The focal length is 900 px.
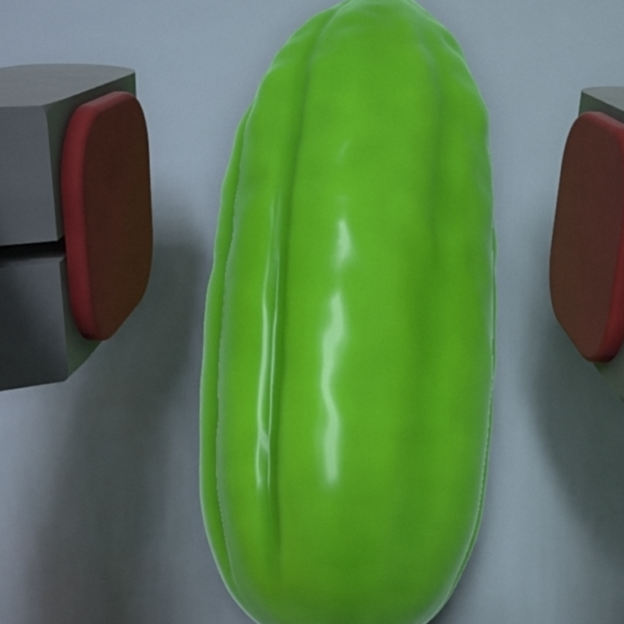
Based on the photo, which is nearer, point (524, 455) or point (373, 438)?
point (373, 438)

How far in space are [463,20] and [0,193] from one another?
0.443ft

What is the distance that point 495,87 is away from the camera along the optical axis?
0.201m

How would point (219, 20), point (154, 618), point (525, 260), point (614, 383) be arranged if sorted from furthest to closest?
1. point (219, 20)
2. point (525, 260)
3. point (154, 618)
4. point (614, 383)

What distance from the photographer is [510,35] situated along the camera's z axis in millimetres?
205

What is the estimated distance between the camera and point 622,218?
0.106 meters

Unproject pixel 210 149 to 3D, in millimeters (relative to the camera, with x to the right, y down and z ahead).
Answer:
(-22, -35, 196)

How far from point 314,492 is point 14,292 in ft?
0.157

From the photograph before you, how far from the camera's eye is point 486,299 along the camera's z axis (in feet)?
0.474

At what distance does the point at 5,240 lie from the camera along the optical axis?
0.347 feet

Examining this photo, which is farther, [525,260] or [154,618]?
[525,260]

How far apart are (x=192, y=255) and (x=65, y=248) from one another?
73mm

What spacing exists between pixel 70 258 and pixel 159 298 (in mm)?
73

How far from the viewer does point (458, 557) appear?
134mm

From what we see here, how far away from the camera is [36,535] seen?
0.169 m

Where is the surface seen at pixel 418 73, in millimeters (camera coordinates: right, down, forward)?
(18, -40, 150)

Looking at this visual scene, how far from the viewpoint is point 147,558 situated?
0.167 m

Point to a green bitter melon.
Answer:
(296, 432)
